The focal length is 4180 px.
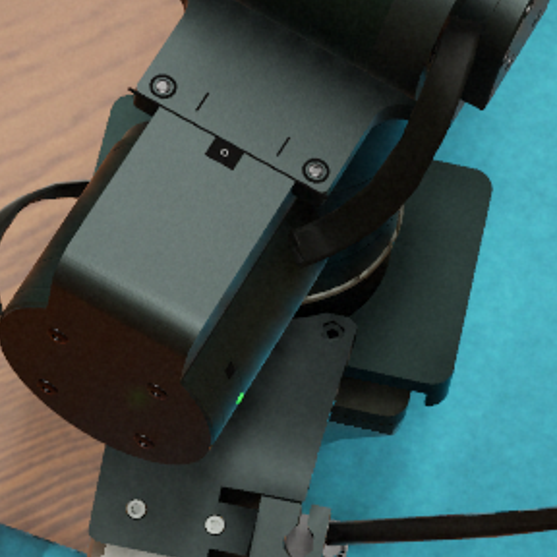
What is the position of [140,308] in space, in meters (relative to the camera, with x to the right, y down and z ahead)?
(-0.031, 0.007, 0.929)

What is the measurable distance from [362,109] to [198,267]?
57 millimetres

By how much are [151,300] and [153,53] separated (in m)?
0.31

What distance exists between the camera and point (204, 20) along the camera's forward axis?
961 mm

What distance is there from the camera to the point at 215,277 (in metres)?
0.93

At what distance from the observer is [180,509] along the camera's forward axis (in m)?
1.04

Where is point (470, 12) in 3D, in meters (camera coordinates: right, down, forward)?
(0.042, -0.059, 0.923)

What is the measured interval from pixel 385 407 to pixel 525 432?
12.0 centimetres

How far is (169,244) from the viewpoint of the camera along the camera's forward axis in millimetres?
934

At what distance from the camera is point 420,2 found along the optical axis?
2.996 ft

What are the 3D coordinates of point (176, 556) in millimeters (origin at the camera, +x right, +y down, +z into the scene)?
(-25, 69, 1042)

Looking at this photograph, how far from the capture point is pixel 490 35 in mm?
925

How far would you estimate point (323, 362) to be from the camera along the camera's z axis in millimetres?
1052

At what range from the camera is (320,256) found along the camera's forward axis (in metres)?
0.96

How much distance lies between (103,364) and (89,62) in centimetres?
28.5

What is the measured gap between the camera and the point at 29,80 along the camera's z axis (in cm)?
122.4
